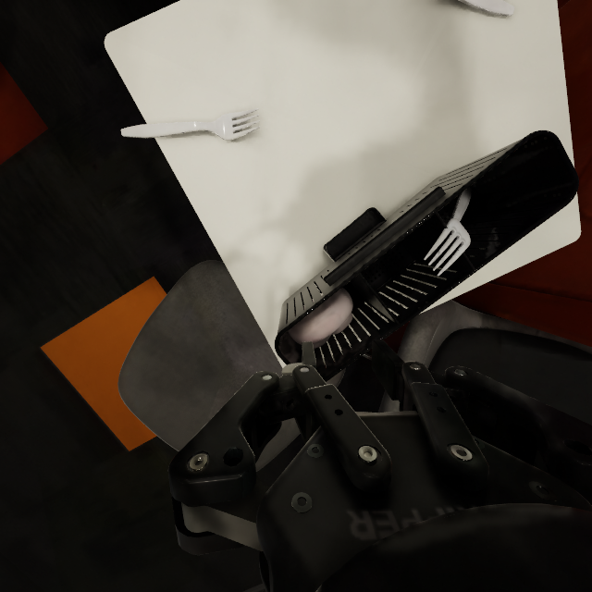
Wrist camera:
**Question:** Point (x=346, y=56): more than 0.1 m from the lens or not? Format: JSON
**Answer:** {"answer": true}

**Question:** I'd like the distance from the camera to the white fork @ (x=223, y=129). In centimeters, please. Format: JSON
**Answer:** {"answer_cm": 26.7}

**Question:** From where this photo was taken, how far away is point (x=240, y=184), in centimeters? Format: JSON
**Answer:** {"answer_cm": 28.1}

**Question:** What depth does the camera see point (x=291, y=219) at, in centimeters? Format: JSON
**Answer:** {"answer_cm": 28.9}

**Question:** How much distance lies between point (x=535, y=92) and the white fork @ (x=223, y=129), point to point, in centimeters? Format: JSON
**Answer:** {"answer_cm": 34.5}

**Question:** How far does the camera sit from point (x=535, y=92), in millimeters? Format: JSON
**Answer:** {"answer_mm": 264}

